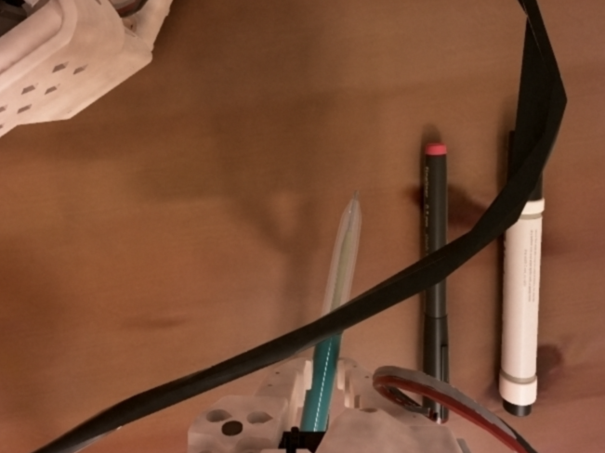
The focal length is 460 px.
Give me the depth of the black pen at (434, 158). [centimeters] 20.1
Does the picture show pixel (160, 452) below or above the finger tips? below
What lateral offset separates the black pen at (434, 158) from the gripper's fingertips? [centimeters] 5.9 right
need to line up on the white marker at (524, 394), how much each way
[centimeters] 10.8 right, 3.0 down
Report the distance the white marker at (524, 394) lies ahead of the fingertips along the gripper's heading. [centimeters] 2.9
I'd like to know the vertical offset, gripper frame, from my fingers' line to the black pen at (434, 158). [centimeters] 8.3 up
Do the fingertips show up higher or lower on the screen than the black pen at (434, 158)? lower
